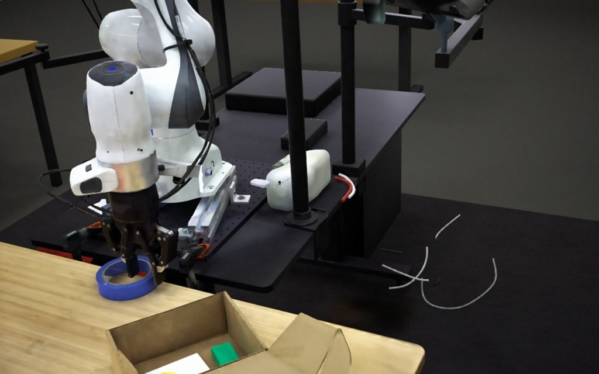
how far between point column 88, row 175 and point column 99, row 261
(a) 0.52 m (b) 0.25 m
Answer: (a)
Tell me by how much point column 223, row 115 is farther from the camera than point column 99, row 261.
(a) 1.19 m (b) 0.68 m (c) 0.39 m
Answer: (b)
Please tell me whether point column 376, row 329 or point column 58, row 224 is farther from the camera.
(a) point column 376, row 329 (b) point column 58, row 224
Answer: (a)
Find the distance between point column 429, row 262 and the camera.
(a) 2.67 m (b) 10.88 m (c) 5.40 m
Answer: (a)
